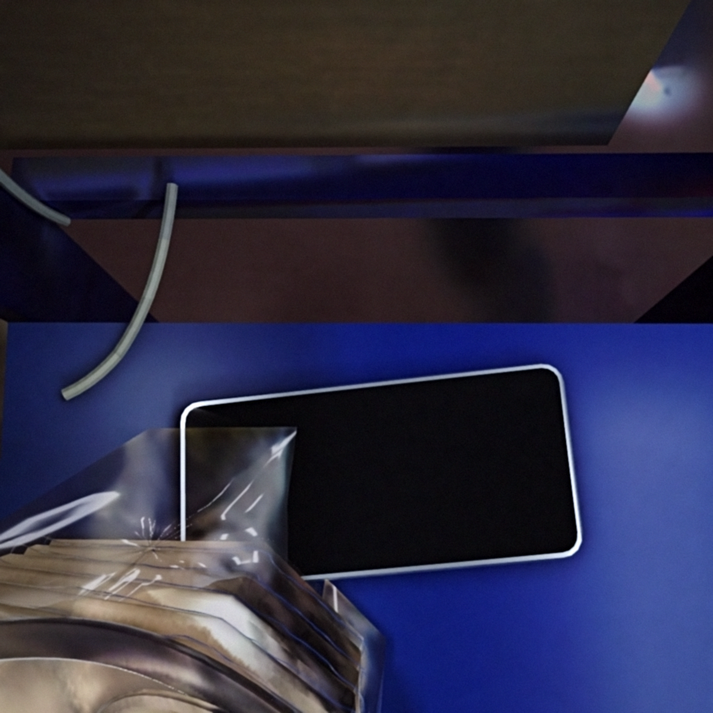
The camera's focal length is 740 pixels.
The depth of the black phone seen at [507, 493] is 29.1 centimetres.
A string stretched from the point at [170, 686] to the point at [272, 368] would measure 13.6 centimetres.
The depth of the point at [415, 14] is 29.5 centimetres.
